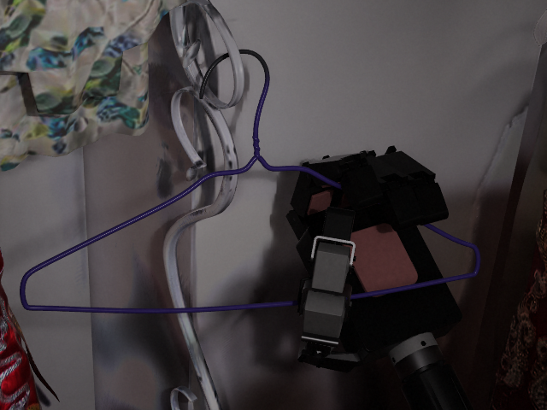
Operator: If you stretched a string from the spot at pixel (157, 196) straight to the spot at pixel (530, 391), how long would it be (meters)? Roughly is fine. Leave out the unit.
Robot: 0.4
Operator: In three-dimensional space, how far apart are the spot at pixel (500, 197) and the spot at pixel (4, 137) (meters)? Roughly is fine. Leave out the unit.
Robot: 0.7
Operator: how about the spot at pixel (26, 221), is it farther than 2 m from the camera
(yes/no)
Robot: no
Operator: What is the depth separation between the spot at pixel (49, 27) and the spot at pixel (157, 196), the farther of the two (meters)? Roughly is fine. Leave out the unit.
Robot: 0.4
Operator: Is the spot at pixel (500, 197) or the spot at pixel (530, 391) the nearer one?
Robot: spot at pixel (530, 391)
Operator: How far off is the spot at pixel (418, 43) from the spot at pixel (26, 221) (meters)? Roughly is fine. Leave out the unit.
Robot: 0.5
Operator: Report the depth value at the spot at pixel (4, 137). (Unit: meters) Roughly is fine. Leave out the unit.
Robot: 1.2
Operator: Depth of the spot at pixel (418, 43) from the viewer (meters)? Roughly is fine. Leave out the unit.
Robot: 1.4
